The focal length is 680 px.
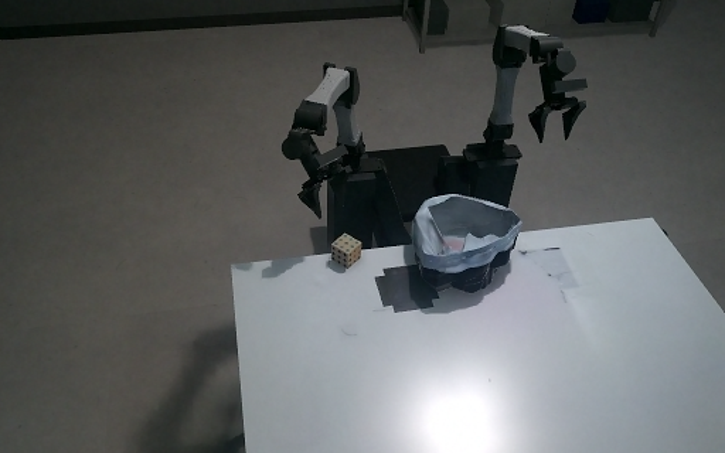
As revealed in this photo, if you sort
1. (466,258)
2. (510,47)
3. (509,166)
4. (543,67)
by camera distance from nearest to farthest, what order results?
(466,258) → (543,67) → (510,47) → (509,166)

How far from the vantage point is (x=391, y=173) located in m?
2.589

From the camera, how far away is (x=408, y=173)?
259.3 centimetres

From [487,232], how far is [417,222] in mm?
233

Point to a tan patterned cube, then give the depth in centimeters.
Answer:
(346,254), 176.8 centimeters

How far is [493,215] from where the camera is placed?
73.87 inches

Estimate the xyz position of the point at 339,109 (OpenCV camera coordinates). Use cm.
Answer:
(-6.8, -34.2, 198.5)

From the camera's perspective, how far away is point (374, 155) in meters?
2.672

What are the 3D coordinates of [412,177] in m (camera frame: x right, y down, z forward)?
(0.191, -0.186, 2.575)

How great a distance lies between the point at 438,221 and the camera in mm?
1900

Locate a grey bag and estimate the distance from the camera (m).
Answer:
[482,244], 1.684 m

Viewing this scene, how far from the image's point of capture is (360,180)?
7.296 ft

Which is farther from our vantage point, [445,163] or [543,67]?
[445,163]

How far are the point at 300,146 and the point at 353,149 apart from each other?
502mm

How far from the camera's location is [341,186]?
5.816 ft

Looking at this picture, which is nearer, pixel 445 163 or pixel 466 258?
pixel 466 258

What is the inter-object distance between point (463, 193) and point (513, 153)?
0.730ft

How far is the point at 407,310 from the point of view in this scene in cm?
170.4

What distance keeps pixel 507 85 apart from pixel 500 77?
36mm
